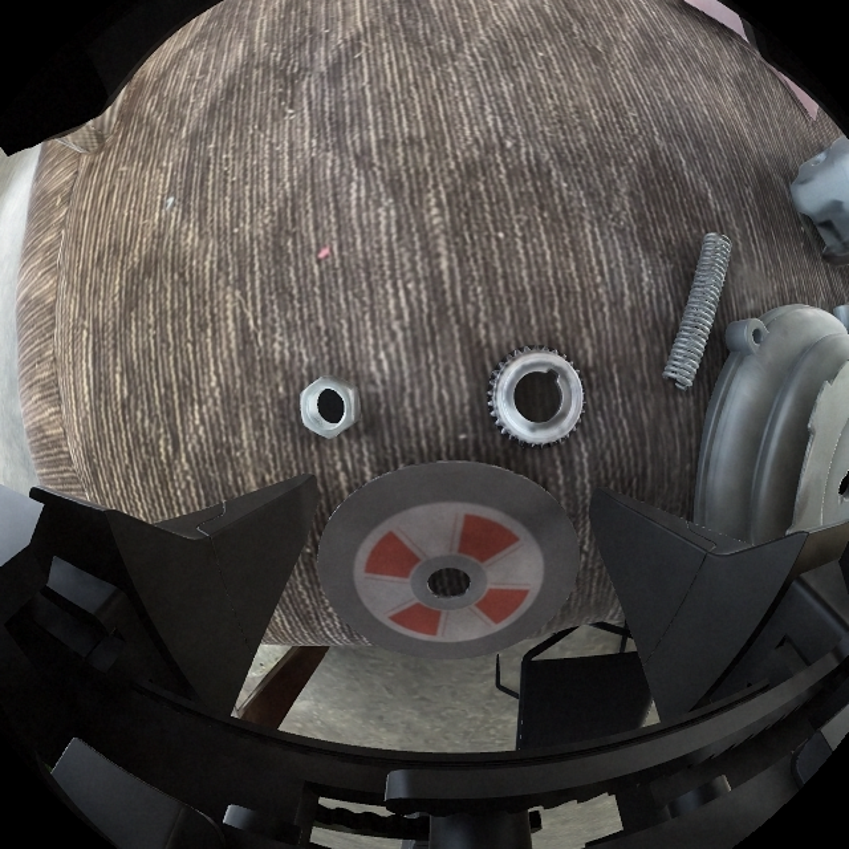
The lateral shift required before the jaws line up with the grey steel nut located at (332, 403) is 43 mm left.
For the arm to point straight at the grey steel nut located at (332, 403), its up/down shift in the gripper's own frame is 24 mm up.
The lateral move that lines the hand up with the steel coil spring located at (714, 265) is 96 mm right.
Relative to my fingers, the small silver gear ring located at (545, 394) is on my right.
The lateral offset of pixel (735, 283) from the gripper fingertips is 119 mm right.
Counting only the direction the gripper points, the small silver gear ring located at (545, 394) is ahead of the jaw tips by 18 mm.
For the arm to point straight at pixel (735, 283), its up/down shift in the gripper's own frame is 80 mm up.
